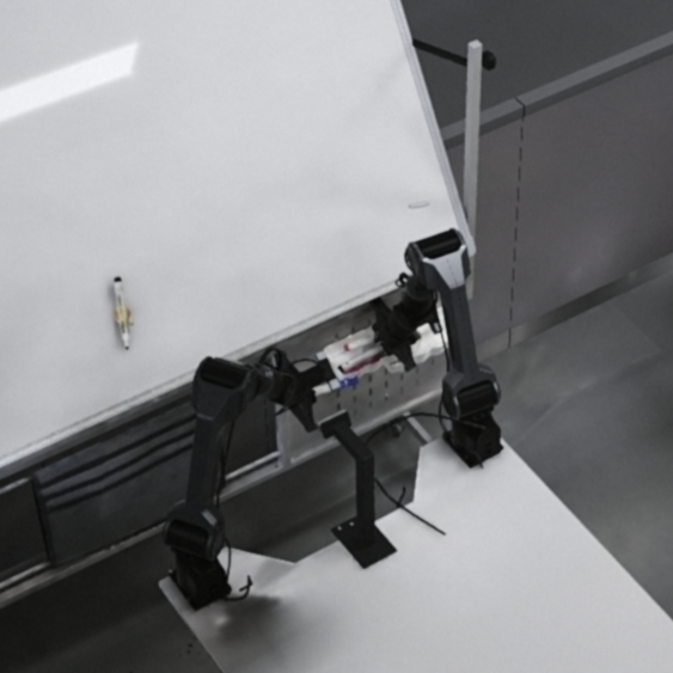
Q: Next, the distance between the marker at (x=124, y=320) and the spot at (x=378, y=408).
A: 0.8 meters
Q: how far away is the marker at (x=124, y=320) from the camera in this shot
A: 3.5 meters
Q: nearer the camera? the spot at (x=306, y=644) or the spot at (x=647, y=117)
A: the spot at (x=306, y=644)
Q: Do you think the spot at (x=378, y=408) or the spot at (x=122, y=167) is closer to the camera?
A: the spot at (x=122, y=167)
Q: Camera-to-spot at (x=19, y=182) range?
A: 3.4 meters
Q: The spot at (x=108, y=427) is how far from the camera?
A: 3.6 meters
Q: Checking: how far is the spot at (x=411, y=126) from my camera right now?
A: 3.7 meters
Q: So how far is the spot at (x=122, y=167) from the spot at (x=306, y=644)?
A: 0.9 meters
